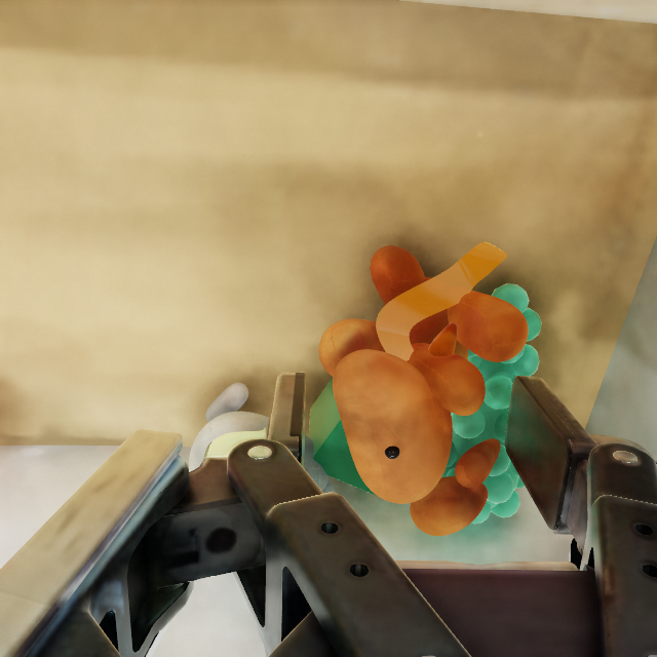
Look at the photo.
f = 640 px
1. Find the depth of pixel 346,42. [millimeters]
I'd say 159mm.
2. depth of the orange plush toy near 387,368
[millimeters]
Maybe 147mm.
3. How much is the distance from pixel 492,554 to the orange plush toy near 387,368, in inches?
It comes to 3.3in.
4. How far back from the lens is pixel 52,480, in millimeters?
Pixel 52,480 sits about 211mm away.
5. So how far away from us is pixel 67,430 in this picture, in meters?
Roughly 0.227m.
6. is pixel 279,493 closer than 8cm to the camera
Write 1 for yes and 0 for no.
0
